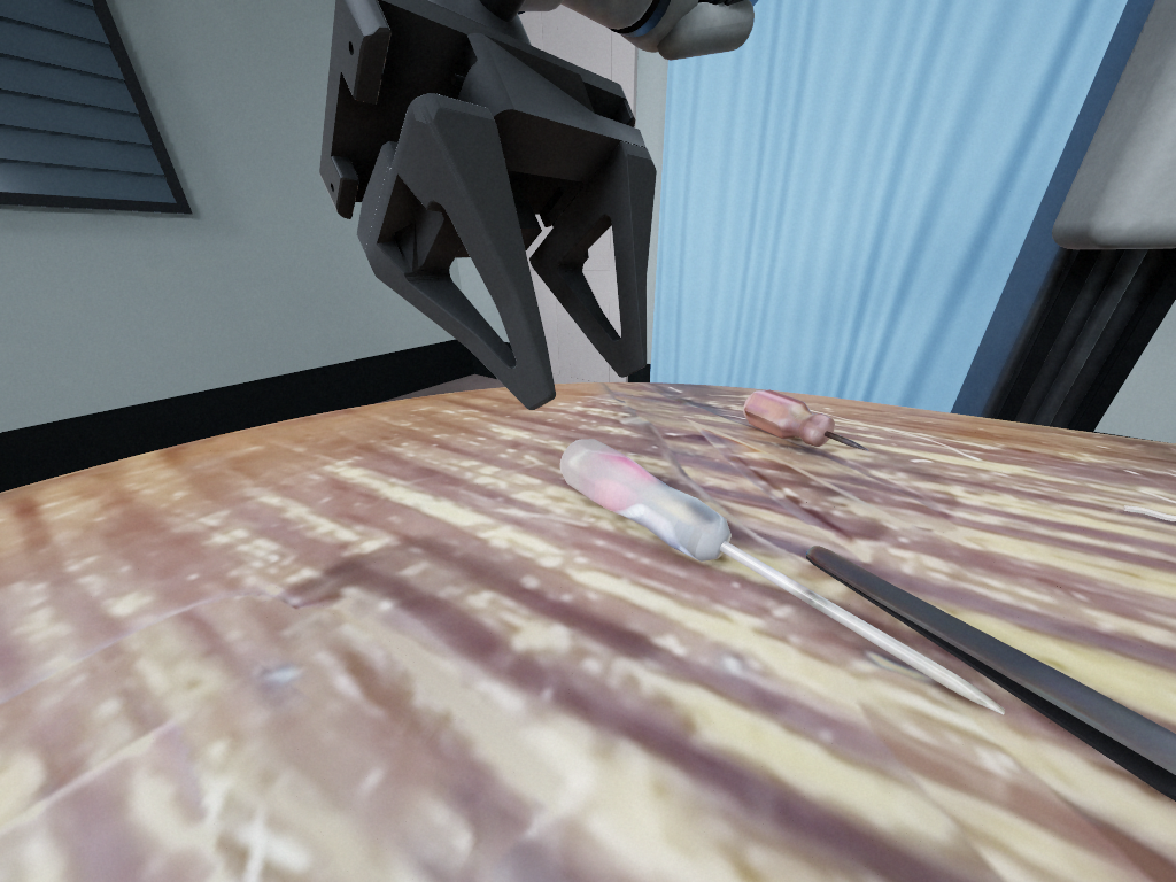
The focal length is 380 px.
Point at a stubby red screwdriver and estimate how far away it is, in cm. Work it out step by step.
Pixel: (770, 415)
Edge pixels: (745, 403), (858, 443)
Span in pixels = sqrt((858 - 745)^2 + (443 - 403)^2) = 120 px
True span: about 6.2 cm
Distance from the camera = focal length * true span / span in pixels = 380 * 6.2 / 120 = 19.6 cm
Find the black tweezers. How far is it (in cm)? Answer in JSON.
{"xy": [1132, 751], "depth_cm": 8.0}
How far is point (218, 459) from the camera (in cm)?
20.7
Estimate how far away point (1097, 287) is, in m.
0.40
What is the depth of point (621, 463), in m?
0.15
